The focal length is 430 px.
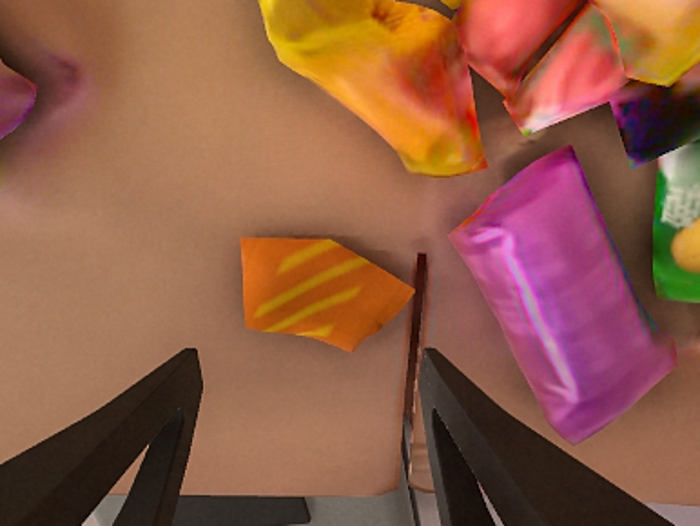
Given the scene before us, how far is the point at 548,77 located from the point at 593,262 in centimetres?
5.0

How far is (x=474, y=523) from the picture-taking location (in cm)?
9.3

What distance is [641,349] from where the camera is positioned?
0.135 m

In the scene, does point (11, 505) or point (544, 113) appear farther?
point (544, 113)

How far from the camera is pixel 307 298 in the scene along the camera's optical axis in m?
0.127

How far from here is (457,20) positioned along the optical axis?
3.79 inches

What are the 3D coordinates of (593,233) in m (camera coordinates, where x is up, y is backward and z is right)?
(0.009, -0.117, 0.064)

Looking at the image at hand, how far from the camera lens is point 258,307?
126 millimetres

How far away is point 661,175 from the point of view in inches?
4.61

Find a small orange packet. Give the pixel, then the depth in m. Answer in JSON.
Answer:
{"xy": [334, 285], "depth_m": 0.127}

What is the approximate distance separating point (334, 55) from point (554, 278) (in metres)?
0.079

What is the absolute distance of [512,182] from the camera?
4.42 inches

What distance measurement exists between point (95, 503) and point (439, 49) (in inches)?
4.13

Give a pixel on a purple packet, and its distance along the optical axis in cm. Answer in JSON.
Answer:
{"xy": [564, 311], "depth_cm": 12.2}

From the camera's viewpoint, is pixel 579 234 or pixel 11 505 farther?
pixel 579 234

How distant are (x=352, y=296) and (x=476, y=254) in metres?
0.037

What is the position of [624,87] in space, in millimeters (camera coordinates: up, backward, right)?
(41, -99, 63)

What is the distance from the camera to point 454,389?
0.294ft
